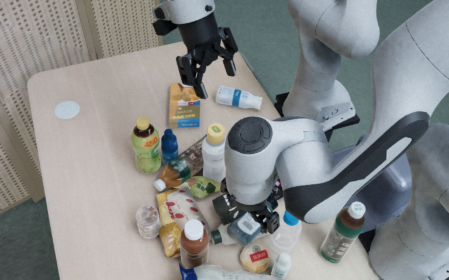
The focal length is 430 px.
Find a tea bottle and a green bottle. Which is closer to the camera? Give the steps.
Tea bottle: at (336, 238), depth: about 93.4 cm
Green bottle: at (140, 142), depth: about 104.5 cm
Depths: 93.4 < 104.5
Closer to the camera: tea bottle
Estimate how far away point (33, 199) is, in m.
1.91
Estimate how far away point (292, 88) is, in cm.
123.6
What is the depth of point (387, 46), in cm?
57.7
